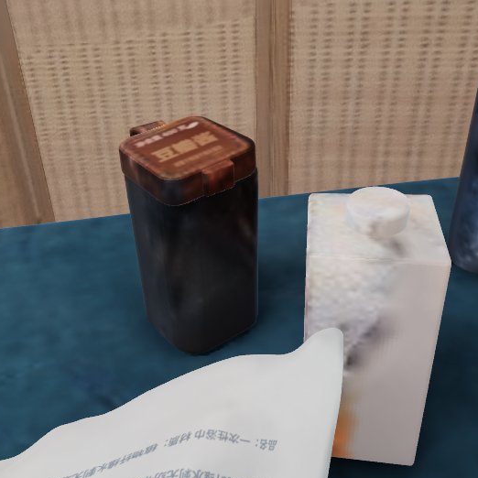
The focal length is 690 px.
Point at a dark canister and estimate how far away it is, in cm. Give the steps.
Pixel: (174, 178)
Edge pixels: (121, 169), (255, 150)
Size in the image = √((255 - 121)² + (169 - 150)²) = 135 px
Actual size ≈ 6.8 cm
Depth = focal length · actual size / size in the image = 690 · 6.8 / 135 = 34.8 cm
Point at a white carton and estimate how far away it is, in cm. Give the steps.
Pixel: (376, 306)
Edge pixels: (304, 323), (439, 327)
Size in the image = √((439 - 304)² + (327 - 323)²) = 135 px
Actual size ≈ 5.3 cm
Depth = focal length · actual size / size in the image = 690 · 5.3 / 135 = 27.1 cm
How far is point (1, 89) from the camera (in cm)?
125.5
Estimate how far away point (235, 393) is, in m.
0.236
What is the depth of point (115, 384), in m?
0.381
